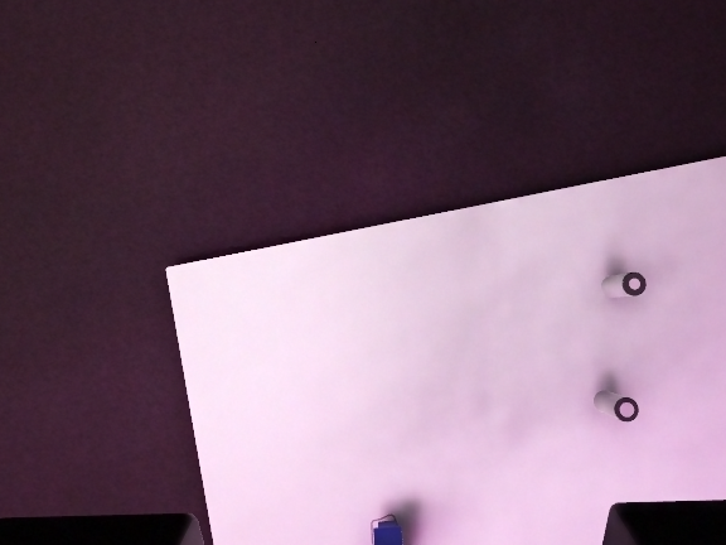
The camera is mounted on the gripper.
The scene depth at the surface at (652, 492) is 8 in.
Relative to the camera, the surface at (426, 150) sits at a depth of 9 in.
The direct distance between the surface at (465, 276) and the surface at (305, 250) works out to 2 in.
The distance from the camera to the surface at (590, 22) comes out to 9 in.
